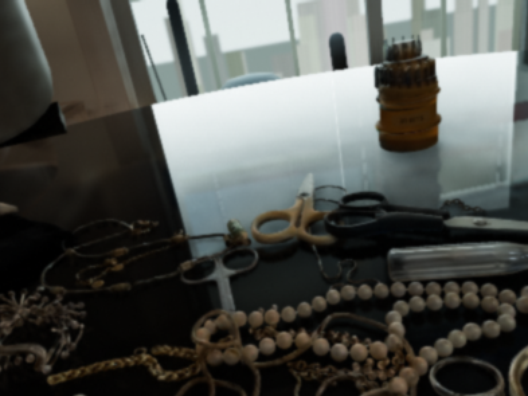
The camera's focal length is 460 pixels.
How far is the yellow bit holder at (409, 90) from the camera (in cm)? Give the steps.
True size ≈ 8.6 cm
Edge pixels: (406, 40), (409, 151)
Apparent size = √((409 - 406)² + (151 - 40)²) = 111 px
Distance = focal length · true size / apparent size = 460 · 8.6 / 111 = 35.6 cm
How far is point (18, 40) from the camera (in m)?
0.10
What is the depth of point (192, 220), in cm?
32.1
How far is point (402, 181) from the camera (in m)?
0.32
